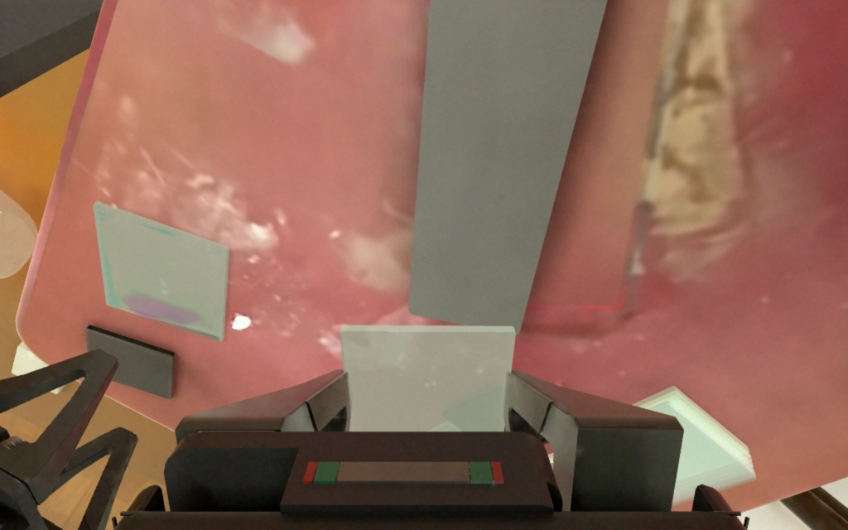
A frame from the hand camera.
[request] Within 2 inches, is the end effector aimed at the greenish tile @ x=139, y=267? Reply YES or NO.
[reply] NO.
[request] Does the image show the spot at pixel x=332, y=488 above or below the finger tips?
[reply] In the image, the spot at pixel x=332, y=488 is below the finger tips.
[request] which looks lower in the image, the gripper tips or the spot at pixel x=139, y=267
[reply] The gripper tips are lower in the image.
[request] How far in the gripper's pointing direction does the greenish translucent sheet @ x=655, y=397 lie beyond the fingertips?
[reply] It's 9.5 centimetres.
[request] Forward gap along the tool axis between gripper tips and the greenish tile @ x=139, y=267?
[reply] Roughly 11.9 centimetres.
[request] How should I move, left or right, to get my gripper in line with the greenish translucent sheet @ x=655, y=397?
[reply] Right, as far as I can tell.
